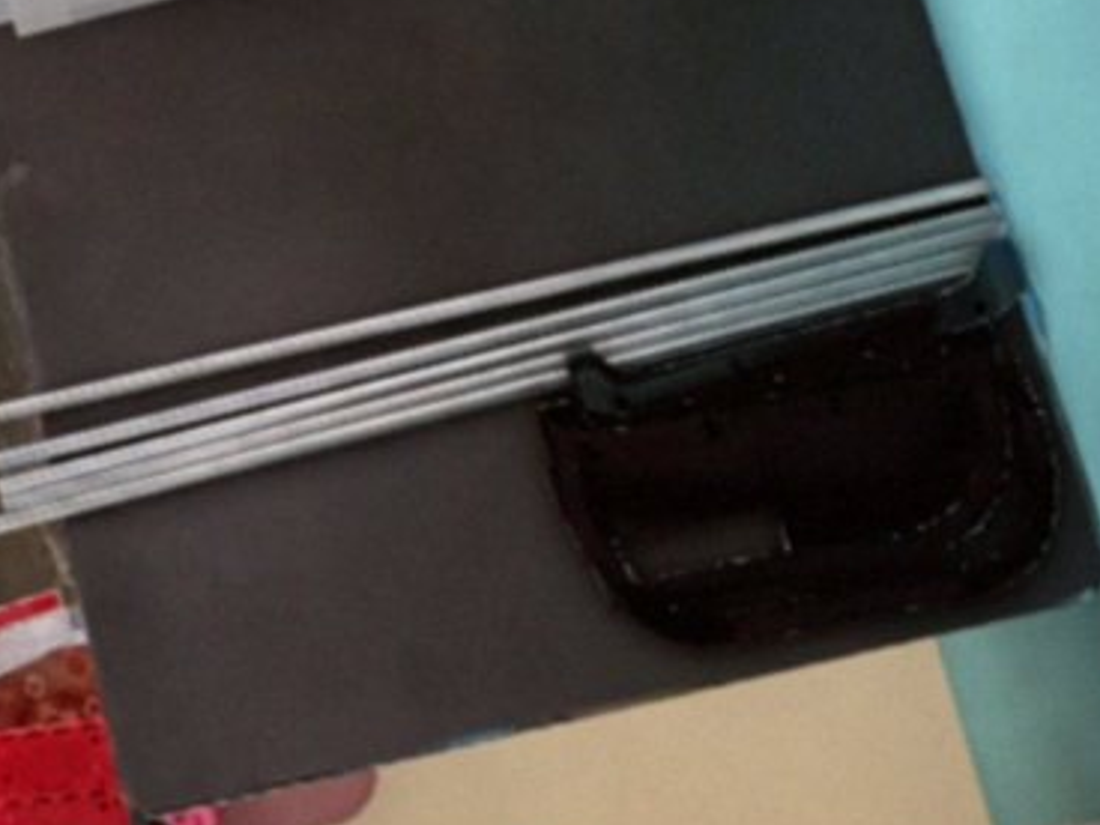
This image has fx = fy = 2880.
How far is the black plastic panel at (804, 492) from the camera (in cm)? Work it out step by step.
True size ≈ 30.0 cm
Edge pixels: (571, 537), (1051, 446)
Apparent size = √((1051 − 571)² + (537 − 446)²) = 489 px
Distance from the camera = focal length × true size / apparent size = 2880 × 30.0 / 489 = 176.7 cm
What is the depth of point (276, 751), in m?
1.758
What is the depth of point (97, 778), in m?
2.166
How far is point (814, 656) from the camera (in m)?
1.755
